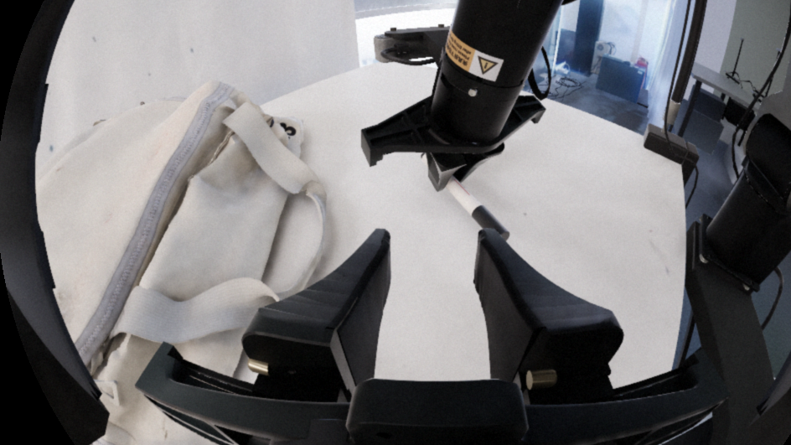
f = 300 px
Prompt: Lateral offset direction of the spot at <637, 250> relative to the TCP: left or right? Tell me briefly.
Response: Looks like right.

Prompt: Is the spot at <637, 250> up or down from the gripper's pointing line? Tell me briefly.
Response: Move the gripper down.

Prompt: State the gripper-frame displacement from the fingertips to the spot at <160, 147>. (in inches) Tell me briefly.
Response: About 10.5in left, 1.1in up and 3.8in forward.

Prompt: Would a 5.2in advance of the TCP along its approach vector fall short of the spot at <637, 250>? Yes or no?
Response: No

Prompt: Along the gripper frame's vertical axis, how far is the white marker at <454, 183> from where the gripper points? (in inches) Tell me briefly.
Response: Move the gripper 1.4in down.

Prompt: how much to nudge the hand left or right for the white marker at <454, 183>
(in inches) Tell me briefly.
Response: About 0.7in right, I think.

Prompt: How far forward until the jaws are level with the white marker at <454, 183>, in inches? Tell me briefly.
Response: 5.9in in the pointing direction.

